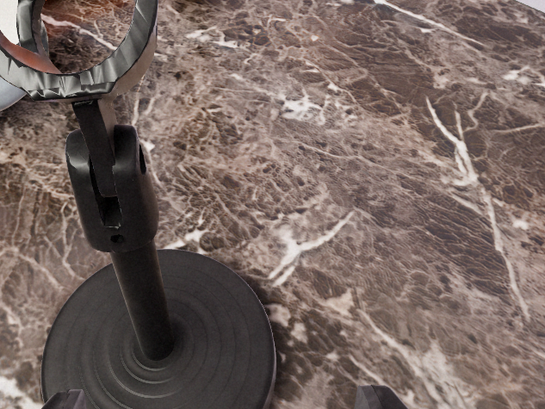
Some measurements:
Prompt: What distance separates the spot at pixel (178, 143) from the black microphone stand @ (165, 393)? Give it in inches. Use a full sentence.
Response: The vector from the spot at pixel (178, 143) to the black microphone stand @ (165, 393) has a length of 6.7 inches.

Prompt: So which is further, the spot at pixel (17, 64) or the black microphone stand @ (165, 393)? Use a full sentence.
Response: Of the spot at pixel (17, 64) and the black microphone stand @ (165, 393), the more distant from the viewpoint is the black microphone stand @ (165, 393).

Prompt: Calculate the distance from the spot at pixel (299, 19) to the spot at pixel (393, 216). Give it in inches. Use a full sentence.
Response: The direct distance between the spot at pixel (299, 19) and the spot at pixel (393, 216) works out to 8.2 inches.

